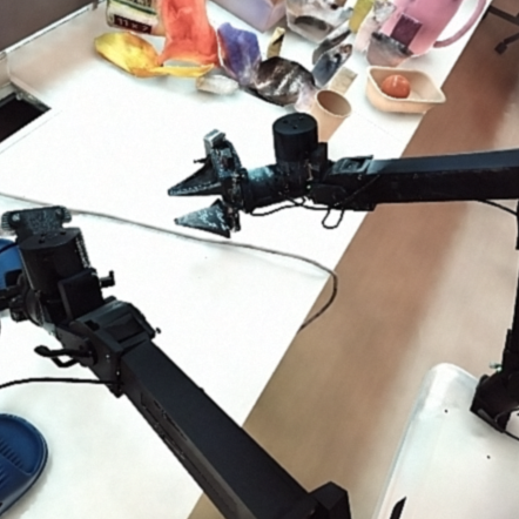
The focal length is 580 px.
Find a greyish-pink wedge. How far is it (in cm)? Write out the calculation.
Pixel: (391, 53)
Edges: (368, 44), (401, 63)
Span in the image = sqrt((401 - 368)^2 + (63 - 44)^2) = 38 px
Real span ≈ 9.0 cm
Depth = focal length * real span / span in the image = 580 * 9.0 / 38 = 137.4 cm
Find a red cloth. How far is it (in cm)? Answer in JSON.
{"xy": [188, 13], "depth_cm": 110.6}
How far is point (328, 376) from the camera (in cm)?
181.5
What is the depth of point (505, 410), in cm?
91.4
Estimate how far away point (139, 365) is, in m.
0.487
